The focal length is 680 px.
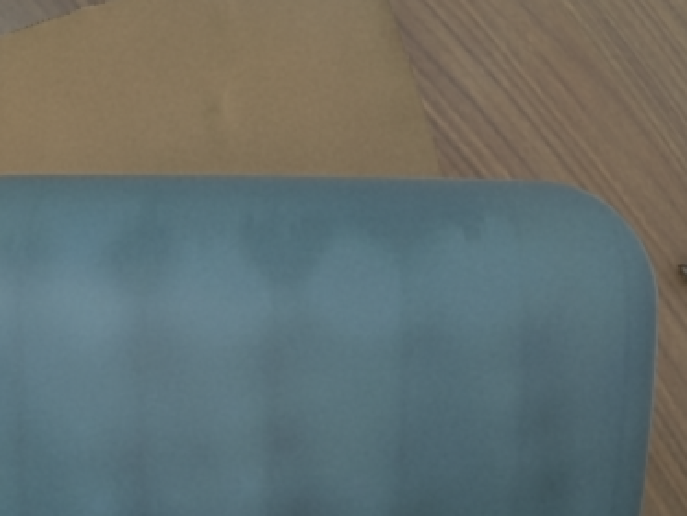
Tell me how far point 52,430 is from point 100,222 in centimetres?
1.6

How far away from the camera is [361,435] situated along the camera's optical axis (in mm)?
48

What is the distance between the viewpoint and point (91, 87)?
143 mm

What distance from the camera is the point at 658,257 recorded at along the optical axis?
25.9 centimetres

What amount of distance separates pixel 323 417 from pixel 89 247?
2.1 cm

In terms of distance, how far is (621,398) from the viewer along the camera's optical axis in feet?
0.168

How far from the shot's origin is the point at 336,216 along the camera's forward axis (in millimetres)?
51

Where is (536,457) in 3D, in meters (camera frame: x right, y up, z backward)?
(0.015, -0.015, -0.050)

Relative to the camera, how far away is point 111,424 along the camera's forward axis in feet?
0.150

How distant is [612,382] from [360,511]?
2.2 cm

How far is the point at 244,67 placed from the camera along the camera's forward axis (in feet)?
0.486

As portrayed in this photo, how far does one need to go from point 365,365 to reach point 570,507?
0.021 m

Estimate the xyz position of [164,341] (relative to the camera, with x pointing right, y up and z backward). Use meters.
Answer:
(-0.013, -0.006, -0.047)

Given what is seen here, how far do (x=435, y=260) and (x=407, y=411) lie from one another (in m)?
0.011

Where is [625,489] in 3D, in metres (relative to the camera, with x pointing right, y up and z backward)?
(0.024, -0.020, -0.052)

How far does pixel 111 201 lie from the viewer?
5.0 cm

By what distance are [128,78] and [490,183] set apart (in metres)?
0.112

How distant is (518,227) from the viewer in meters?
0.052
